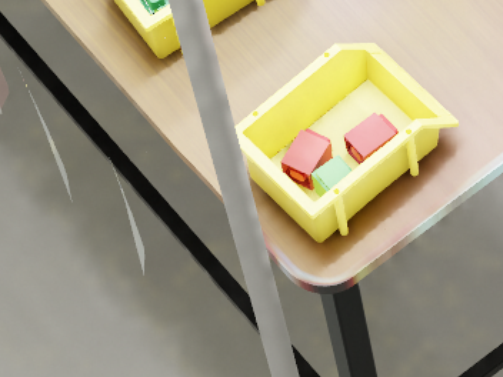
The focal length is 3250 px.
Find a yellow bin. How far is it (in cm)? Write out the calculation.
Location: (350, 72)
Edges: (270, 196), (411, 78)
Size in the image = √((411 − 270)² + (196 − 78)²) = 184 px
Real size ≈ 16.9 cm
Depth = focal length × real size ÷ size in the image = 3250 × 16.9 ÷ 184 = 298.5 cm
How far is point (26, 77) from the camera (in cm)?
391.2
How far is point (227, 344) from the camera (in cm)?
373.4
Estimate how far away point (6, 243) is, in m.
3.817
